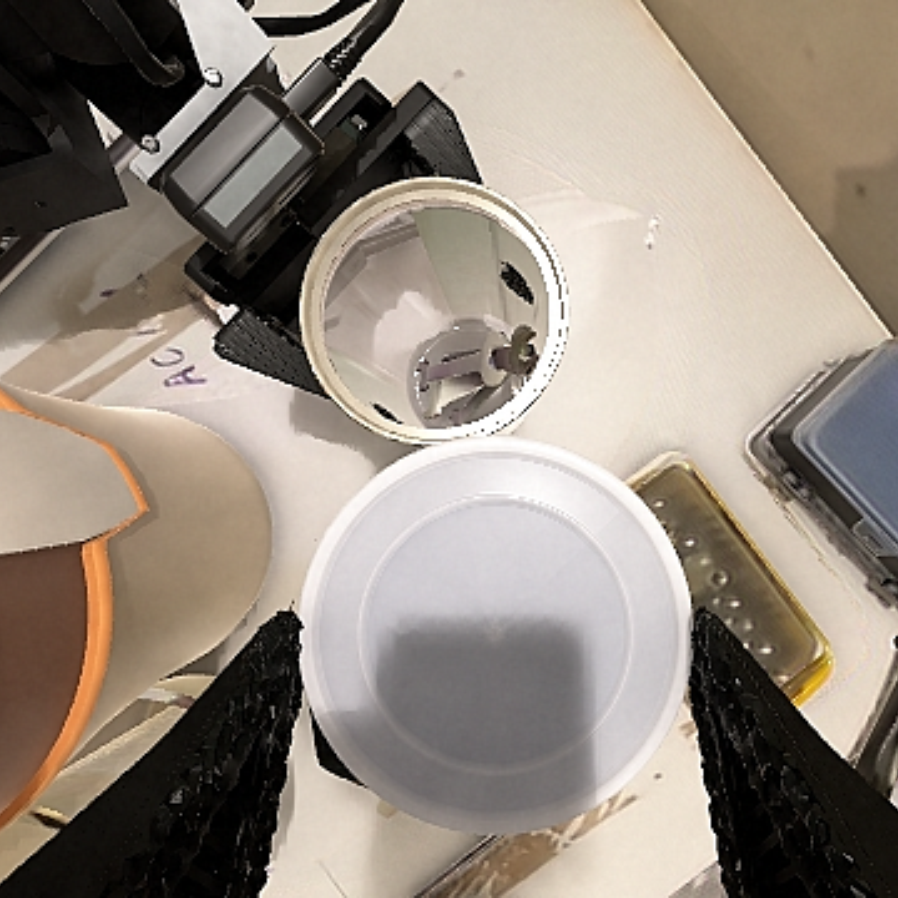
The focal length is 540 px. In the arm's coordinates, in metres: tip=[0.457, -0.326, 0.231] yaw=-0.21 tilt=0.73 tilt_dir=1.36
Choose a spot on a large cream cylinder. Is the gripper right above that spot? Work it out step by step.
Large cream cylinder: pixel (46, 490)
Going straight down, the gripper lands at: (502, 509)
Offset right in the image ≈ -0.144 m
Offset up in the image ≈ 0.027 m
Image right, in the arm's axes = (cos(yaw), sin(yaw)) = (cos(-0.21), sin(-0.21)) = (0.978, -0.208)
Image up, in the arm's axes = (-sin(yaw), cos(yaw)) = (0.208, 0.978)
Move = offset right × image right + offset up × image up = -0.144 × (0.978, -0.208) + 0.027 × (0.208, 0.978) = (-0.135, 0.056) m
Target = tip + move = (0.457, -0.326) + (-0.135, 0.056) = (0.322, -0.270) m
Length of the move = √((-0.135)² + 0.056²) = 0.146 m
Lined up (within 0.02 m)? 0.146 ≥ 0.02, so no
